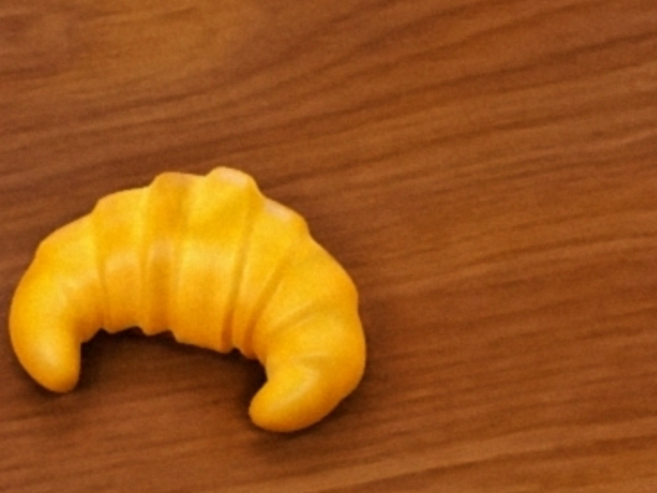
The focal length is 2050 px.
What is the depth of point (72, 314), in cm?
37.6
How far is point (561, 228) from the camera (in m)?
0.39
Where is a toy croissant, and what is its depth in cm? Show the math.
Location: (222, 242)
Edges: (34, 260), (359, 319)
Size in pixels = √((359 - 34)² + (319 - 260)²) = 330 px
Real size ≈ 6.1 cm
Distance = focal length × real size / size in pixels = 2050 × 6.1 / 330 = 37.9 cm
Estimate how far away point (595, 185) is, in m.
0.40
